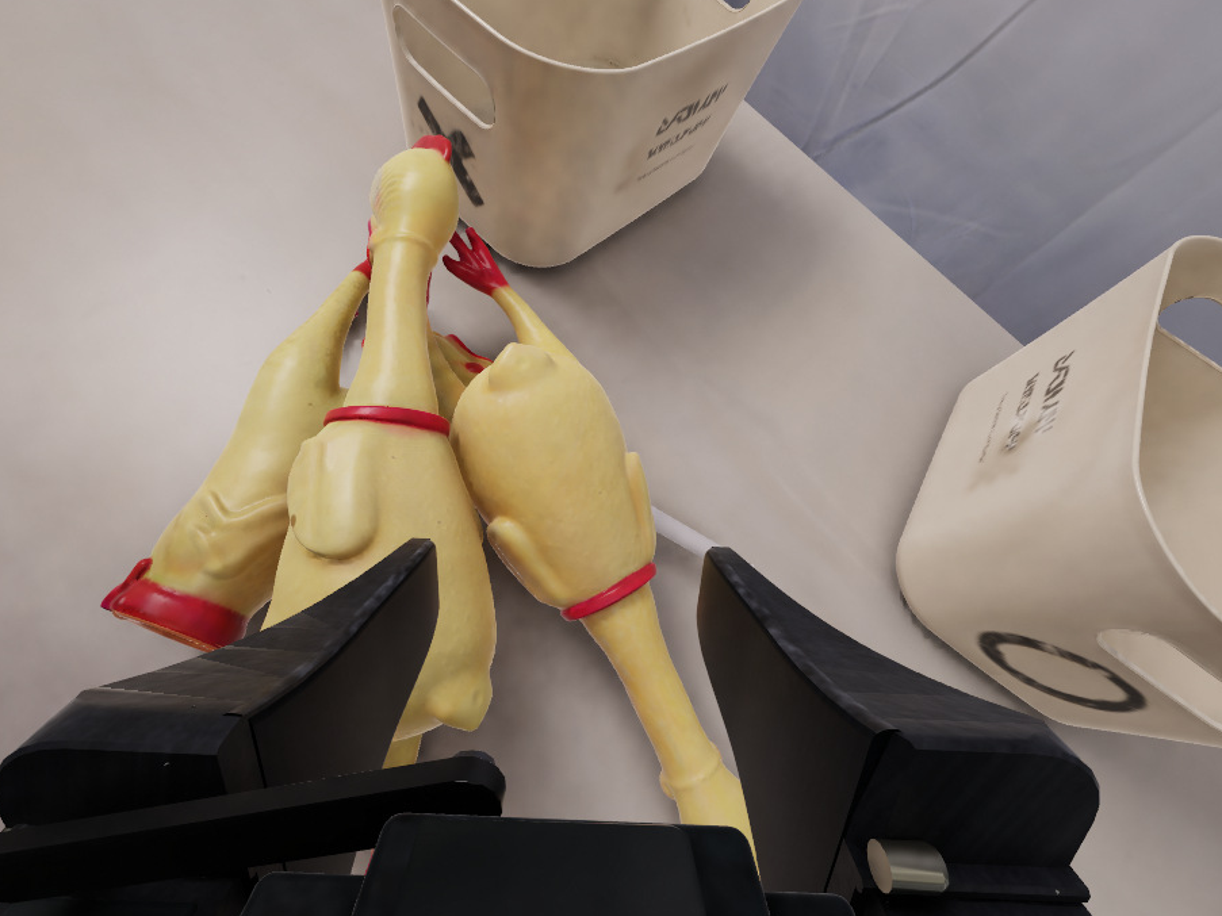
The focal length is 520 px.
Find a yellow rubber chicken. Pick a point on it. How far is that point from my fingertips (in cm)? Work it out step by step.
Where the fingertips would meet: pixel (569, 579), depth ≈ 12.5 cm
Yellow rubber chicken: pixel (598, 564), depth ≈ 22.3 cm
Ahead = object depth − fingertip depth = 22.3 − 12.5 = 9.8 cm
Right of the fingertips ≈ 1.1 cm
Down from the fingertips ≈ 1.7 cm
Total distance = √(ahead² + right² + down²) = √(9.8² + 1.1² + 1.7²) = 10.0 cm
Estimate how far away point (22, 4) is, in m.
0.368
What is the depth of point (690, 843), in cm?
3.0
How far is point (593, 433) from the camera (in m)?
0.224
